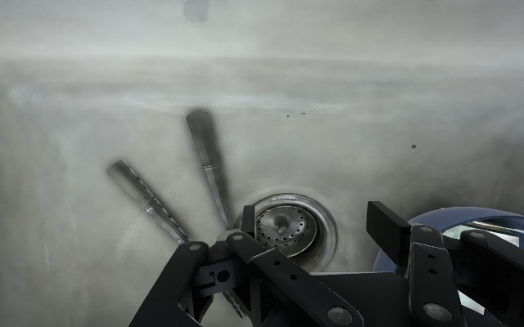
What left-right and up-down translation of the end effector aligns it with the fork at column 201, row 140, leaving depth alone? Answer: left 3.4 inches, up 1.6 inches
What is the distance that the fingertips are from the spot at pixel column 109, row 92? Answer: 7.8 inches
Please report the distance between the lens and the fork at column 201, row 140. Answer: 9.0 inches
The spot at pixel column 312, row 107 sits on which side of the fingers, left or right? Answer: right
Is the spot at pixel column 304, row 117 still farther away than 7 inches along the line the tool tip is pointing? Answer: nope
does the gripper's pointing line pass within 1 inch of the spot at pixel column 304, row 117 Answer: nope
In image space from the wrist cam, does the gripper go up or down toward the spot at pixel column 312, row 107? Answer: up
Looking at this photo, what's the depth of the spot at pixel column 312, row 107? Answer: 9.1 inches
